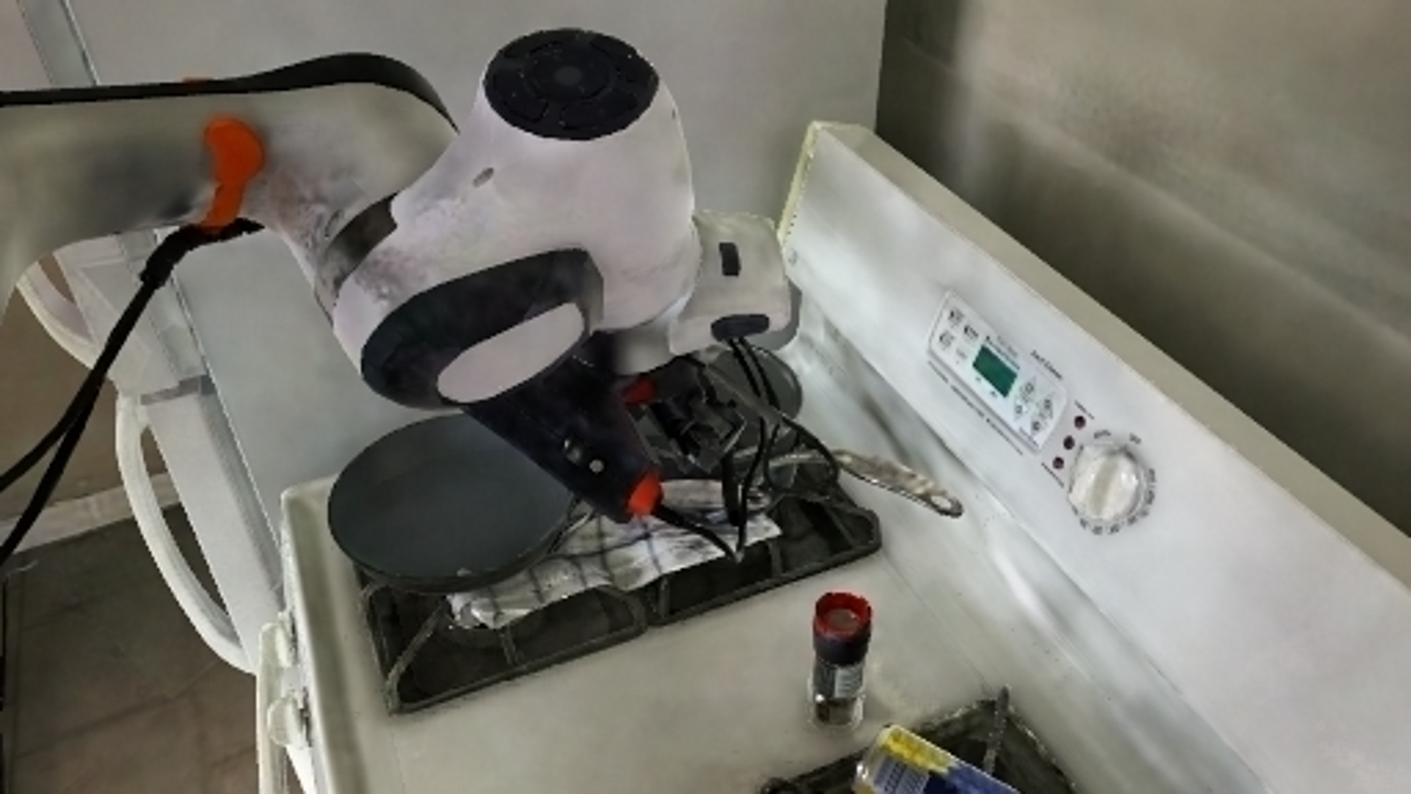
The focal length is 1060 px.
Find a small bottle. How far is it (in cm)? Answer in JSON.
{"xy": [833, 649], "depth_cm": 72.9}
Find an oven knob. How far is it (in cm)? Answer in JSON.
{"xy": [1098, 481], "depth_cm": 68.4}
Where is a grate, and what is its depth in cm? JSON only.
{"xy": [863, 514], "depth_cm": 92.9}
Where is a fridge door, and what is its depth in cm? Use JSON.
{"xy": [177, 412], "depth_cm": 95.2}
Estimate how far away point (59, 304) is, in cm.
89.9
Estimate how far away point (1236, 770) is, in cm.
69.4
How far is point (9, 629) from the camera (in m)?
2.044
